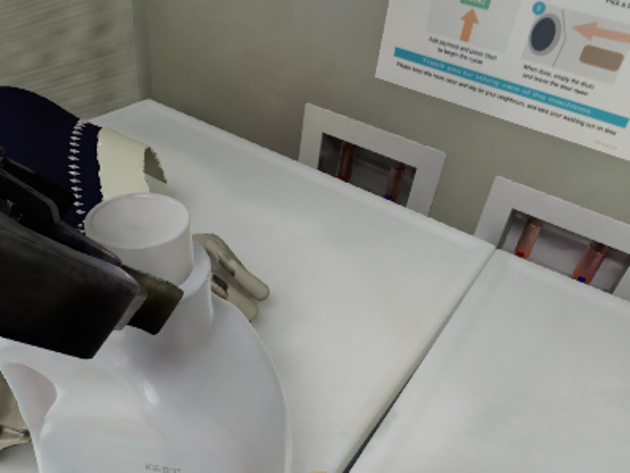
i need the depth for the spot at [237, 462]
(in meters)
0.275
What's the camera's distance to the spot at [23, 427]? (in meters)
0.452
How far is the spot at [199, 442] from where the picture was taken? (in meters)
0.261
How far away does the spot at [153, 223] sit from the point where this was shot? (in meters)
0.255
